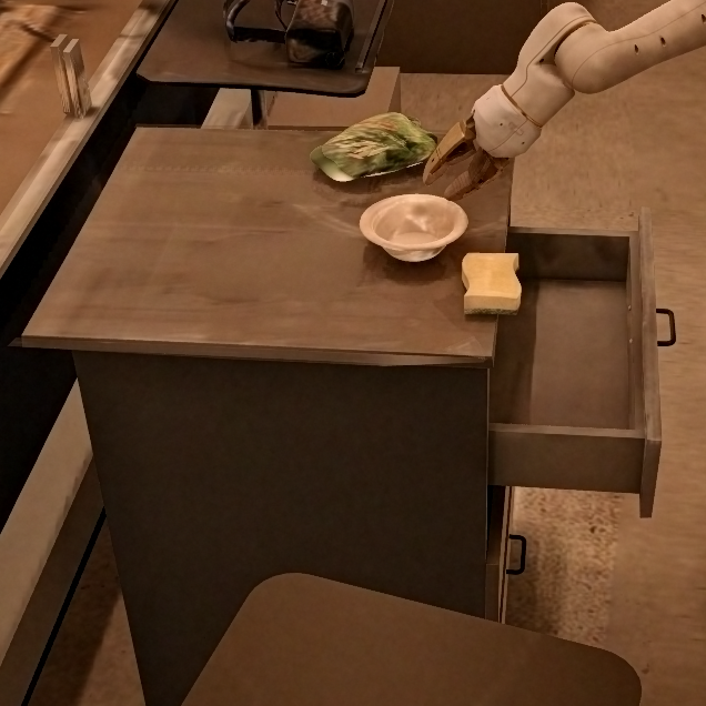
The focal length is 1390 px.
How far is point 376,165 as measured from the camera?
209.7cm

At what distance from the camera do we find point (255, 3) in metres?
2.79

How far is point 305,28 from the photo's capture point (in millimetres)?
2518

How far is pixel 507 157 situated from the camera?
1.91 m

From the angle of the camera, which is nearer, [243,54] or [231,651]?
[231,651]

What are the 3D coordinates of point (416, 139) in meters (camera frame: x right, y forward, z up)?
(0.099, 2.153, 0.331)

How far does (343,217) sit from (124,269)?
330mm

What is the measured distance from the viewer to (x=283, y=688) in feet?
4.51

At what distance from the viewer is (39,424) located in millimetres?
2315

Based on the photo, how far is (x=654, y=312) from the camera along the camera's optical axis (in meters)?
2.03

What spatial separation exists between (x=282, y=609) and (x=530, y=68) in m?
0.81

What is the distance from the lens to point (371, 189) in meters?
2.11

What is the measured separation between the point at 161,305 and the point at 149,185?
338 mm

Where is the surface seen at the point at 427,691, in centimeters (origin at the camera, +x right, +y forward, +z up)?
(7.4, 136.5, -33.2)

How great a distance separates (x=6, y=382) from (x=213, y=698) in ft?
3.08

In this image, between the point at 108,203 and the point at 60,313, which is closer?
the point at 60,313

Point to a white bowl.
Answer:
(416, 235)

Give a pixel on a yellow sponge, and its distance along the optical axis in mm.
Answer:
(478,279), 1844 mm

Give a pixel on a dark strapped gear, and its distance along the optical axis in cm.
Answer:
(321, 19), 254.3 cm

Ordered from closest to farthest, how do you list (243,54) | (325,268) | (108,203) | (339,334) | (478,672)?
(478,672) < (339,334) < (325,268) < (108,203) < (243,54)
